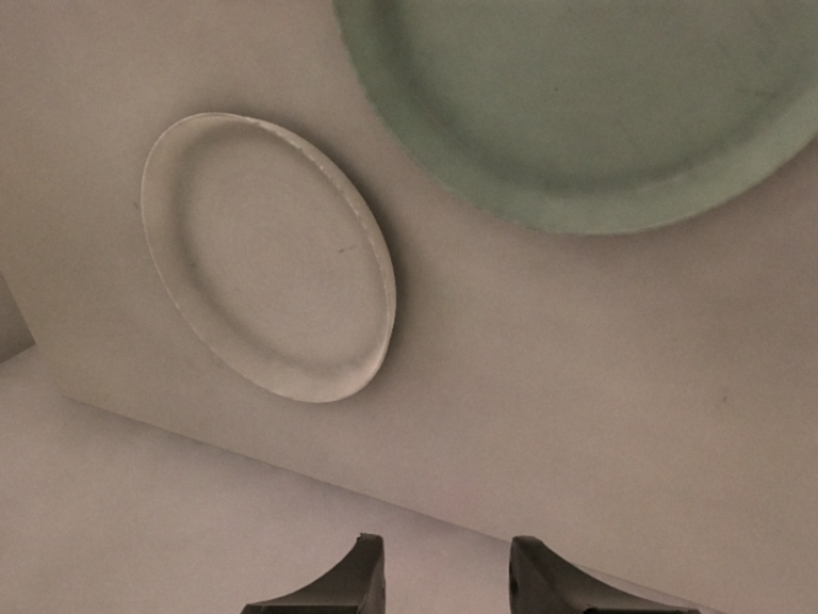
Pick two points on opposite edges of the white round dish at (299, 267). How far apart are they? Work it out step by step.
True span ~ 18.5 cm
Opposite edges: (173, 124), (367, 383)
Apparent span = sqrt((367 - 173)**2 + (383 - 124)**2) = 324 px
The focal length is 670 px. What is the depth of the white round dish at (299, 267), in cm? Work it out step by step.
Depth = focal length * true span / apparent span = 670 * 18.5 / 324 = 38.3 cm
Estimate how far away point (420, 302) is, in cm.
37.0
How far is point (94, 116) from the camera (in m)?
0.44
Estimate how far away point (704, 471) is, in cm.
32.9
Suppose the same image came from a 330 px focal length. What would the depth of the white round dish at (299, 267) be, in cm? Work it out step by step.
Depth = focal length * true span / apparent span = 330 * 18.5 / 324 = 18.8 cm
